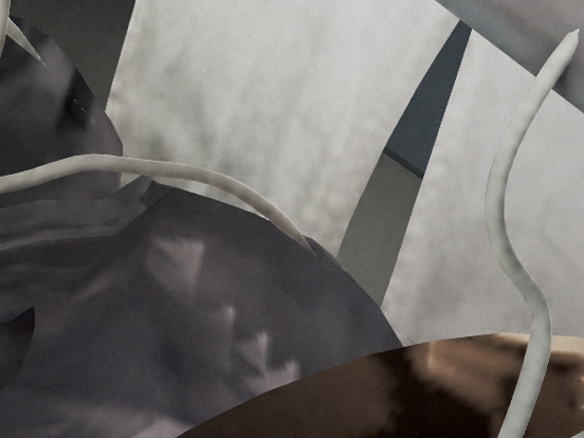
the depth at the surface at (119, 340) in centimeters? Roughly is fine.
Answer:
69
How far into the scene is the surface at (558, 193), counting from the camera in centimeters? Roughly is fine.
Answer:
98
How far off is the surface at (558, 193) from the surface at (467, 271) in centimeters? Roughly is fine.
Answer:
4
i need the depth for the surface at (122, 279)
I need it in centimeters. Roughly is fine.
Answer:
68
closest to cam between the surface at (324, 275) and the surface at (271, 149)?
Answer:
surface at (324, 275)
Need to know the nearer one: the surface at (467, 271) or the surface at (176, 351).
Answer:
surface at (176, 351)
